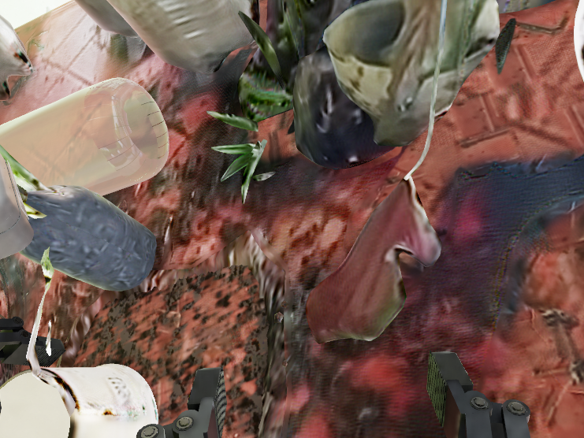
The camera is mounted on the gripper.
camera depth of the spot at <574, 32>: 20.0 cm
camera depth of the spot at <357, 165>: 34.7 cm
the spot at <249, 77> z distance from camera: 42.7 cm
